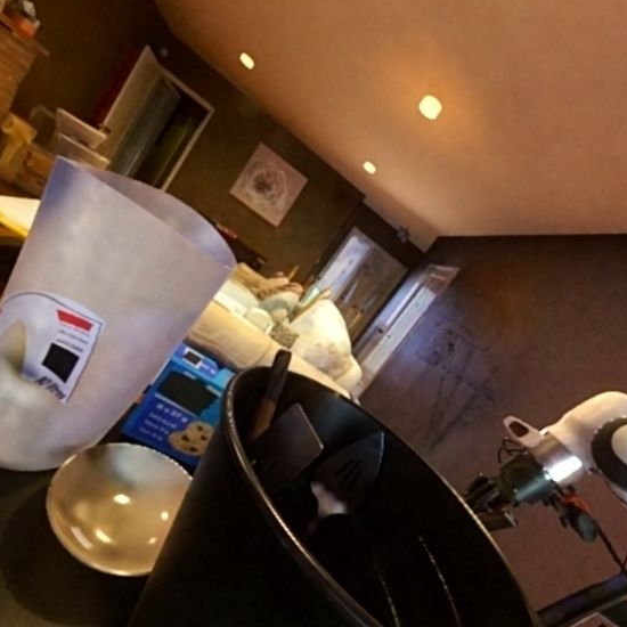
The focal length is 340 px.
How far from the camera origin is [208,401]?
1.701 ft

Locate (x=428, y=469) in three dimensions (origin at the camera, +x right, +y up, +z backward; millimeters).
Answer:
(127, -181, -363)

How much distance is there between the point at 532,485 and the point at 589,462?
9.0 centimetres

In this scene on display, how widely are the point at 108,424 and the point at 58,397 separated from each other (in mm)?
92

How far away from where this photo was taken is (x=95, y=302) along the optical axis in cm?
30.9

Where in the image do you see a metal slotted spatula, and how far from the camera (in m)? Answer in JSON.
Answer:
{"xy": [340, 495], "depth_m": 0.373}

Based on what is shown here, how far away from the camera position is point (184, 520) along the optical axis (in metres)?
0.22

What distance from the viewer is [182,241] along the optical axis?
307 mm

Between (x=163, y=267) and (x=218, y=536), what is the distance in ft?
0.73

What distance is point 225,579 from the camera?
6.78 inches

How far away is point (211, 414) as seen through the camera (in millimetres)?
524

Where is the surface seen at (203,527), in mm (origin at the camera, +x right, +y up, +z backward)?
(-65, -132, -195)

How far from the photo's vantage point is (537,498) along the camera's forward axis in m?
0.53

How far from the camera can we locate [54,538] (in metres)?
0.33

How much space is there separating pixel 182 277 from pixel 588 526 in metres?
0.67
